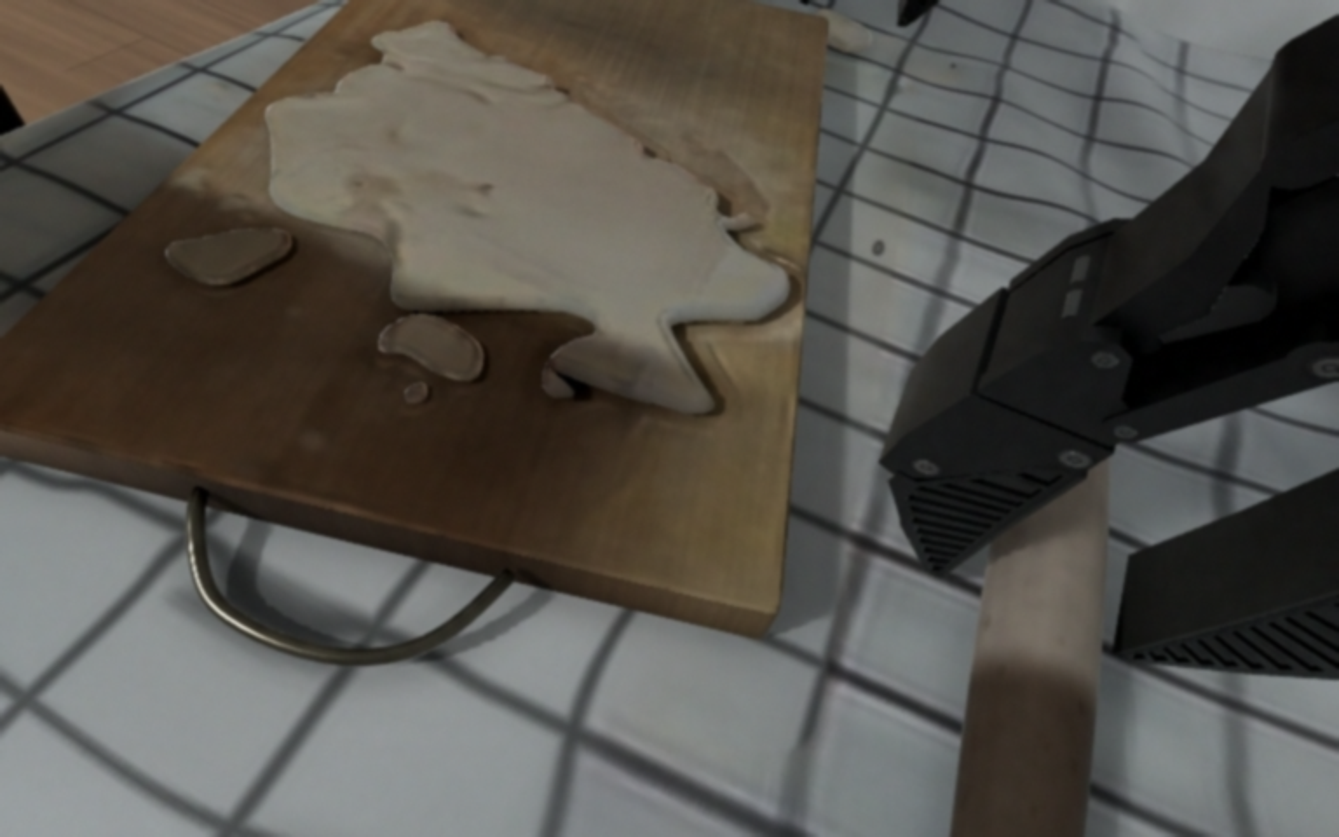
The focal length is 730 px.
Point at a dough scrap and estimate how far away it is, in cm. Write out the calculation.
Position in the image: (424, 335)
Opposite edges: (389, 326), (482, 363)
Size in the image = √((482 − 389)² + (363 − 326)²) = 100 px
Real size ≈ 2.7 cm
Distance from the camera = focal length × real size / size in the image = 730 × 2.7 / 100 = 19.7 cm
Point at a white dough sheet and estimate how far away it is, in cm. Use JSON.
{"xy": [382, 152], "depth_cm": 23.0}
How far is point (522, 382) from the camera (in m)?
0.189
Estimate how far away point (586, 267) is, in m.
0.209
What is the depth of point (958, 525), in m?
0.156
